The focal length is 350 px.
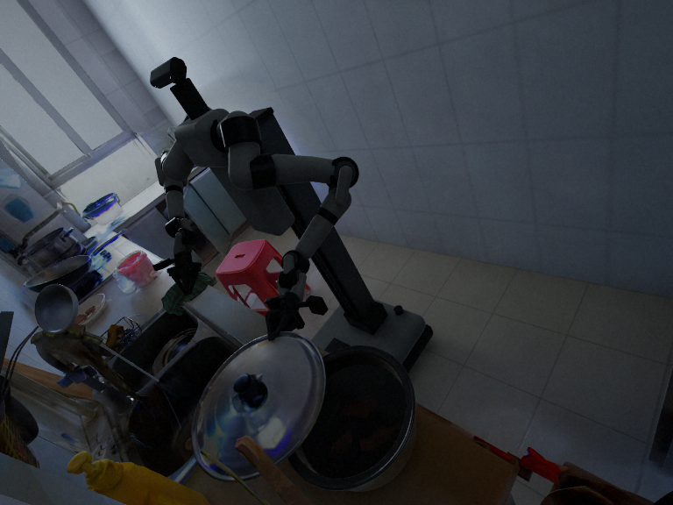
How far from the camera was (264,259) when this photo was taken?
79.52 inches

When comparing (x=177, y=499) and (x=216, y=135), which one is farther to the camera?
(x=216, y=135)

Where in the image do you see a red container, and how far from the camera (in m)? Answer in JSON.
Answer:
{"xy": [143, 276], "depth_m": 1.596}

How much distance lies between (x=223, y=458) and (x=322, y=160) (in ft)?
2.326

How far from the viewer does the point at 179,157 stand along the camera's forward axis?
3.536 feet

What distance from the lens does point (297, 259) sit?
94.1 centimetres

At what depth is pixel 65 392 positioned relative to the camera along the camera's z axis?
104.3cm

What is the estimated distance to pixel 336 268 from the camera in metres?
1.372

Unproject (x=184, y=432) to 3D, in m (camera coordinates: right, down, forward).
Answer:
(-0.494, 0.586, 1.130)

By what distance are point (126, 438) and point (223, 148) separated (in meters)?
0.834

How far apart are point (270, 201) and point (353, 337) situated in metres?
0.823

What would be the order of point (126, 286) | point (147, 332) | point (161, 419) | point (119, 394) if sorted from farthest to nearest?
point (126, 286), point (147, 332), point (161, 419), point (119, 394)

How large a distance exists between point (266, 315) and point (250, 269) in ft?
3.741

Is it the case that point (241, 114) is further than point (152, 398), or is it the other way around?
point (152, 398)

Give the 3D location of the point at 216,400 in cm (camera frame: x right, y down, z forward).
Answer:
(-24.5, 30.0, 70.6)

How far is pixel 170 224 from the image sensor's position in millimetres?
1210

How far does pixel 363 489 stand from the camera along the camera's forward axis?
1.890 ft

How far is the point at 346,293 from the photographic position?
4.766 feet
